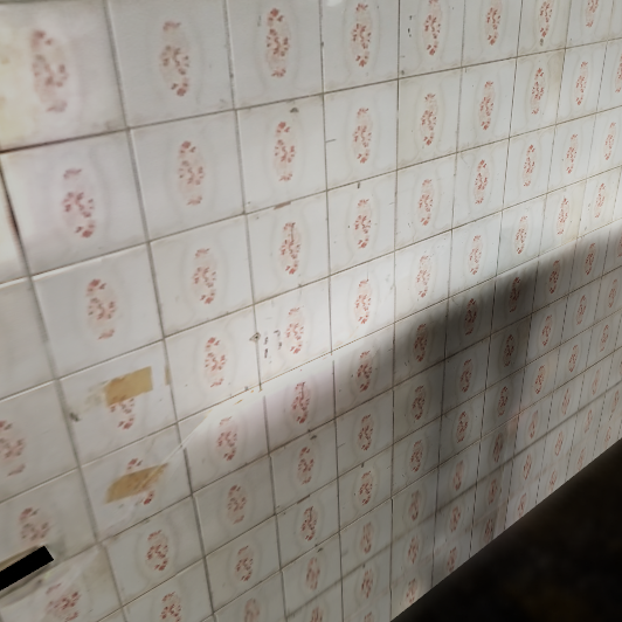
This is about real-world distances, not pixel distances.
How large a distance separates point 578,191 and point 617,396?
901 millimetres

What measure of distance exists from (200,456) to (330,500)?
0.373m

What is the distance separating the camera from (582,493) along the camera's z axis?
6.653ft

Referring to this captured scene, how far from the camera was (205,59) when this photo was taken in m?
0.827

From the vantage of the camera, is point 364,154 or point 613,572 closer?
point 364,154

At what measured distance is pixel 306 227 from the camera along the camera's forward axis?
103.4cm

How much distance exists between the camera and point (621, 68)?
1400 millimetres

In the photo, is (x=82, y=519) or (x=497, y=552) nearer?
(x=82, y=519)

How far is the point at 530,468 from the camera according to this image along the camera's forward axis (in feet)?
6.147

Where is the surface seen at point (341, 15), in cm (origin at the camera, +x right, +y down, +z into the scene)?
(4.5, -42.6, 92.3)

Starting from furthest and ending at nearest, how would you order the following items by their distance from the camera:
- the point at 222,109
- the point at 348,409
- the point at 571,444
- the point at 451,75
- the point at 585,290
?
the point at 571,444
the point at 585,290
the point at 348,409
the point at 451,75
the point at 222,109

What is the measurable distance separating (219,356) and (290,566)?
1.838 ft

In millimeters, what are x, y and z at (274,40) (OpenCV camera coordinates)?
(-50, -368, 875)

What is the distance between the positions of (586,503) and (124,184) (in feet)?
5.771

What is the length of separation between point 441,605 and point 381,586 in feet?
0.770

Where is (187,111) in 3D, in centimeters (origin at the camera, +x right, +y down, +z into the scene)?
(-15.9, -25.9, 84.1)

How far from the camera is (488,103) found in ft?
3.873

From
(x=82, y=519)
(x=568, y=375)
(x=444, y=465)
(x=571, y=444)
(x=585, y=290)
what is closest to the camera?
(x=82, y=519)

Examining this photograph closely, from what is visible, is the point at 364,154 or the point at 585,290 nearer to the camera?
the point at 364,154

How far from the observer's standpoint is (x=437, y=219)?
1.218 metres

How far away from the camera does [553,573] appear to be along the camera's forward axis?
5.866 ft

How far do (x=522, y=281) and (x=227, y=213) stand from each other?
0.814m

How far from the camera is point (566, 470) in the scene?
2.044m
